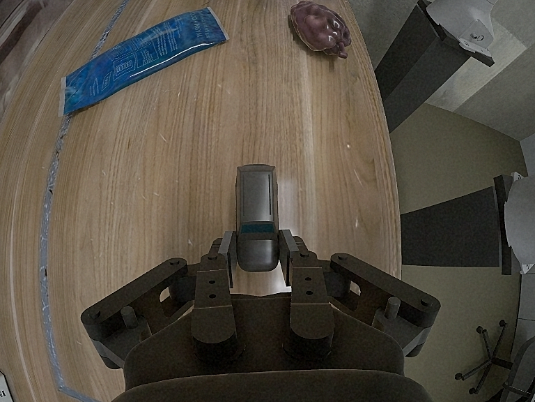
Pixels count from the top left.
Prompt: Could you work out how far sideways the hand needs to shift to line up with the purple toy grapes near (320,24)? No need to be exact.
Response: 3 inches right

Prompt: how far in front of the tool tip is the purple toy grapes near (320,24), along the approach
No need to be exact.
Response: approx. 6 inches

